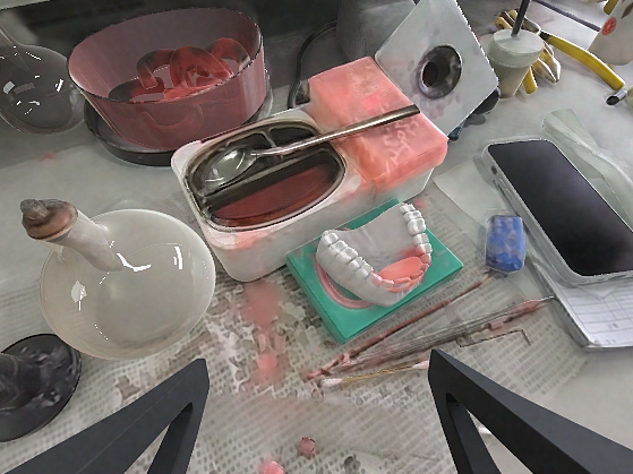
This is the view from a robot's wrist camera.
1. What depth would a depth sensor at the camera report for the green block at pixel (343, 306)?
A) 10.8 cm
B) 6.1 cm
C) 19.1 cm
C
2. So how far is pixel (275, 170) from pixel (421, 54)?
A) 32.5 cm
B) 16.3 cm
B
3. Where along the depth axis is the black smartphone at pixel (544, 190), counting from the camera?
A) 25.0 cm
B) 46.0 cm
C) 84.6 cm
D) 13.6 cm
A
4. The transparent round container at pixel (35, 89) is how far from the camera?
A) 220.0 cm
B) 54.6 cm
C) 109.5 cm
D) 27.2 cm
D
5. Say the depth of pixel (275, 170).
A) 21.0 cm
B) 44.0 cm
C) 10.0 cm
A
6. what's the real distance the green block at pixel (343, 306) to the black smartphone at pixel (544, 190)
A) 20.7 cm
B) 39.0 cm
A
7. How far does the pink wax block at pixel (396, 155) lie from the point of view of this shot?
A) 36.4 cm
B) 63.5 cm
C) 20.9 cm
C
